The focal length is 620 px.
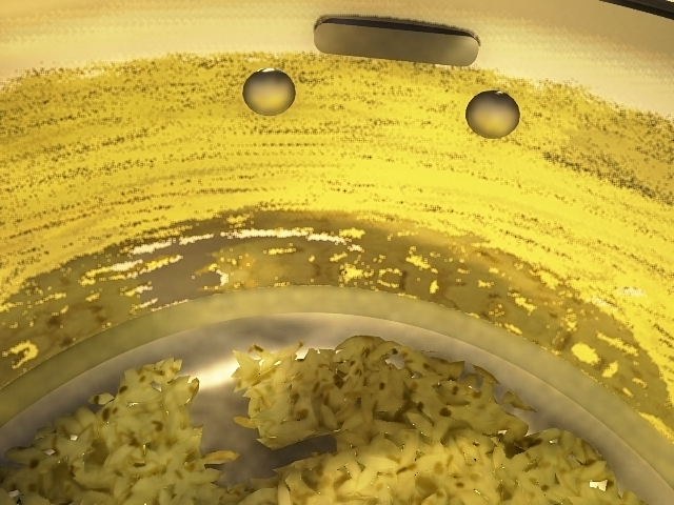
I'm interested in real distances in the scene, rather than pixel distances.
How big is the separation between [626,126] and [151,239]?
0.273ft

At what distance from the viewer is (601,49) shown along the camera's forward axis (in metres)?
0.087

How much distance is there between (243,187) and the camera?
0.115 m

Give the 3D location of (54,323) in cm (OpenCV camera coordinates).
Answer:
(-5.3, 1.3, 11.6)

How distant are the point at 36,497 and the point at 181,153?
6.8 centimetres

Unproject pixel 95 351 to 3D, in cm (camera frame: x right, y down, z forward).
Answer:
(-4.9, 2.0, 12.5)

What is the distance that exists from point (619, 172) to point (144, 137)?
0.250ft

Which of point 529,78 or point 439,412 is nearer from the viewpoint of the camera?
point 529,78

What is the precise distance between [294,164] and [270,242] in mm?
20

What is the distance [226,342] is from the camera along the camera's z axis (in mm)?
135

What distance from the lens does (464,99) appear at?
0.329 feet

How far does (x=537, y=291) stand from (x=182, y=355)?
7.4 centimetres

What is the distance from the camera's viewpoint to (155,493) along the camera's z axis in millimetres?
113

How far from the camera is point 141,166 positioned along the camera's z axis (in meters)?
0.105

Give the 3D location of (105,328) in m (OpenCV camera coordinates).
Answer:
(-0.046, 0.015, 0.124)

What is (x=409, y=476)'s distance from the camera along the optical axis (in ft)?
0.383

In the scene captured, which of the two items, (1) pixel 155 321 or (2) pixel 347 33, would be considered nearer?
(2) pixel 347 33

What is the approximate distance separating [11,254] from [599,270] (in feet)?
0.328

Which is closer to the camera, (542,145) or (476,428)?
(542,145)

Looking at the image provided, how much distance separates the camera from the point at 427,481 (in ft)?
0.389

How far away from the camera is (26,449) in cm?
11.6
